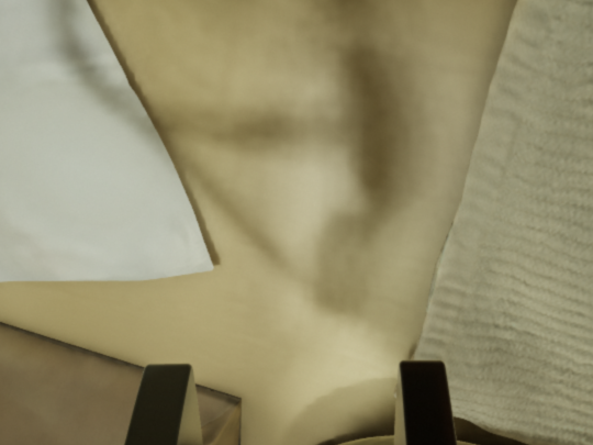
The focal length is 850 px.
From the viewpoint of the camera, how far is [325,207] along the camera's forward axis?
0.30 metres

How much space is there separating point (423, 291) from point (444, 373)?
0.18 meters

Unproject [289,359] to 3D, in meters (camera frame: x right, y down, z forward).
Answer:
(-0.003, 0.058, 0.359)

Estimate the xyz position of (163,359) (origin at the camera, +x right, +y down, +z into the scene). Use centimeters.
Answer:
(-6.0, 6.2, 38.5)

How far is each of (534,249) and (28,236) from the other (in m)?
0.20

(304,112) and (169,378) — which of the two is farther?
(304,112)

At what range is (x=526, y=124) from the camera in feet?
0.79

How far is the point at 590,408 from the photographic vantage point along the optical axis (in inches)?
12.36

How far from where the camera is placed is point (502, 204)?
0.863 ft

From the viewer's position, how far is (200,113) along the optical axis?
286mm

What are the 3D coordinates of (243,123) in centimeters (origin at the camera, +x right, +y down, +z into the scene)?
(-1.8, -3.3, 28.3)

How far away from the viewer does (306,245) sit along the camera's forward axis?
0.31m

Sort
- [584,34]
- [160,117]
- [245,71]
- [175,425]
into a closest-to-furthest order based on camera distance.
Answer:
[175,425] < [584,34] < [245,71] < [160,117]

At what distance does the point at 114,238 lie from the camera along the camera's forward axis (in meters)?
0.34

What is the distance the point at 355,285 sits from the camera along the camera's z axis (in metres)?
0.32

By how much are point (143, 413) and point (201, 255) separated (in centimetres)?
20.1

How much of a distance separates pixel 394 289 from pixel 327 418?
0.305 feet

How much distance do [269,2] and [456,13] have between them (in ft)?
0.18

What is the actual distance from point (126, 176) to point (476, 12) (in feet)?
0.47

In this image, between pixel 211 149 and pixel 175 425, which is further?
pixel 211 149

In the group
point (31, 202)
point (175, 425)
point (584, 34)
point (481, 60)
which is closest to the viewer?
point (175, 425)

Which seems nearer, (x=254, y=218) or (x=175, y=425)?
(x=175, y=425)

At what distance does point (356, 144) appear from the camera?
10.84 inches
